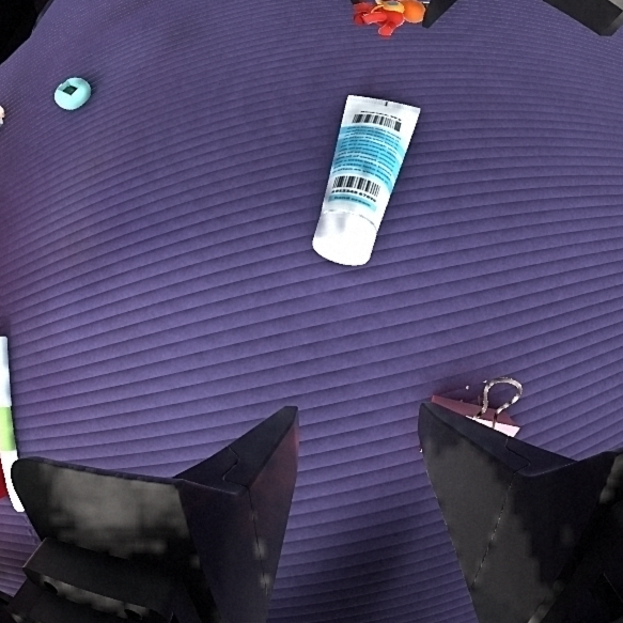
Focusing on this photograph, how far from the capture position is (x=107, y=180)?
0.223 m

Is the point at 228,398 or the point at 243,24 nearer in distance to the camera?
the point at 228,398

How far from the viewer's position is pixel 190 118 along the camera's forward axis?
227 millimetres

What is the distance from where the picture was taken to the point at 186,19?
0.244 m

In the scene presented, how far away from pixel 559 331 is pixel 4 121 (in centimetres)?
52.5

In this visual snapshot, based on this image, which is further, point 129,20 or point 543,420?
point 129,20

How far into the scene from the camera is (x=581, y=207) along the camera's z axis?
210 mm

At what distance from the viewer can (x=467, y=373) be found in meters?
0.198

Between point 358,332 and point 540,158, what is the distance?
0.190 meters

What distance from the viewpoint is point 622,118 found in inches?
8.66

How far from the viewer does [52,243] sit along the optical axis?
8.62 inches

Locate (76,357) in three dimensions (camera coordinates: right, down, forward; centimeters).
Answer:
(-15.8, 2.9, 20.6)

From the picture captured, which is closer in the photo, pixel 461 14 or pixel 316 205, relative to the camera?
pixel 316 205

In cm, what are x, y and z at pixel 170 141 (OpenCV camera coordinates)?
(-9.9, -12.1, 22.5)

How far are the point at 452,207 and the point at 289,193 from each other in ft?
0.338

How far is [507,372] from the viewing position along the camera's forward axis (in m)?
0.198

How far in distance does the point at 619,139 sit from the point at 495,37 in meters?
0.144
